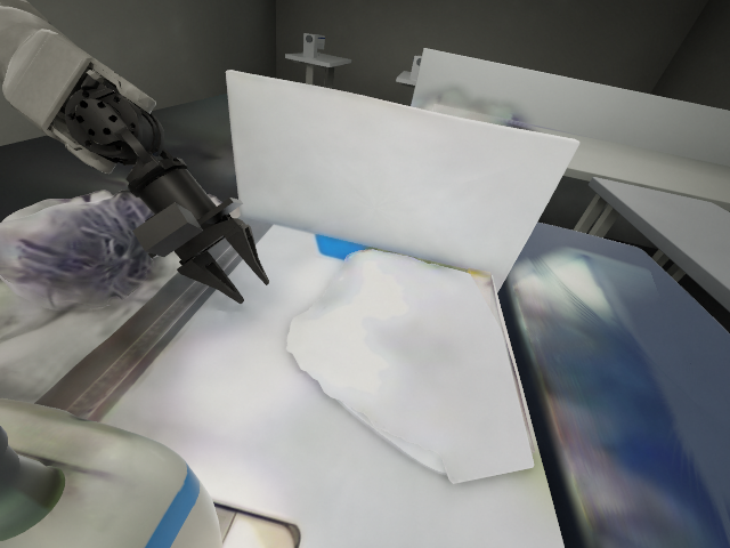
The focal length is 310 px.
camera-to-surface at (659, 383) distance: 516 mm
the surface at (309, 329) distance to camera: 423 mm
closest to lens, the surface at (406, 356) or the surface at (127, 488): The surface at (127, 488)
